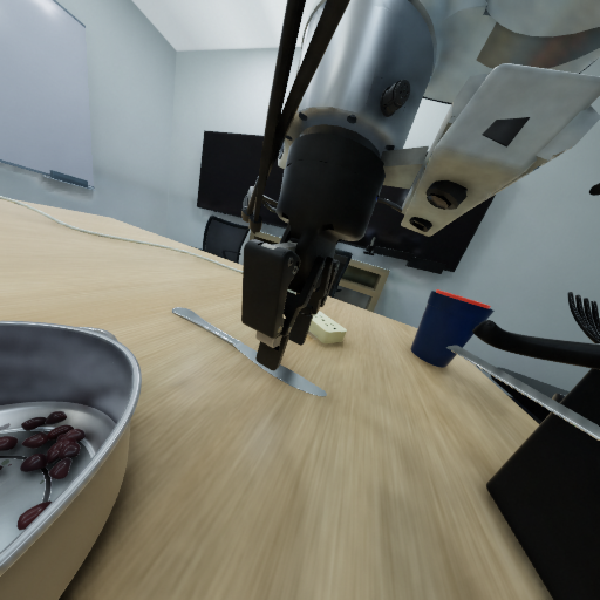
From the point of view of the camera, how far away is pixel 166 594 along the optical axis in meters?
0.064

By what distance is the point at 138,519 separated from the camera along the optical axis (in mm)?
77

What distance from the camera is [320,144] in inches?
4.12

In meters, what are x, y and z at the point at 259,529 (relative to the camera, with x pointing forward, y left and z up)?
(0.084, 0.019, -0.109)

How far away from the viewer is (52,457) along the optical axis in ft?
0.273

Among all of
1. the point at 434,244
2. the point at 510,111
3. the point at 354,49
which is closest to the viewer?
the point at 510,111

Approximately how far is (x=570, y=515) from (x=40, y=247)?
0.677 m

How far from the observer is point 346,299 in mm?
2049

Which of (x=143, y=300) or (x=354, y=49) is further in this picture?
(x=143, y=300)

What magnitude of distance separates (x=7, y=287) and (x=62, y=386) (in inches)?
8.57

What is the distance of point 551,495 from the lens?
0.099m

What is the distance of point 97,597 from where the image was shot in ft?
0.198

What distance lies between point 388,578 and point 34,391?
20.3 centimetres

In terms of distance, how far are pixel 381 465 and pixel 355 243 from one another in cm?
190.8

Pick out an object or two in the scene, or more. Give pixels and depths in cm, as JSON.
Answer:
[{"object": "silver pot", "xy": [74, 365], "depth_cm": 9.8}, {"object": "blue cup", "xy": [449, 324], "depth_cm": 28.2}, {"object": "silver knife", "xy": [280, 372], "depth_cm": 18.6}]

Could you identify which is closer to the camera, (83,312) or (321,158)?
(321,158)

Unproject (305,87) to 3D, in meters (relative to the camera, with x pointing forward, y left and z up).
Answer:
(0.063, -0.002, 0.075)

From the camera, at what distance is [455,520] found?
0.108 metres
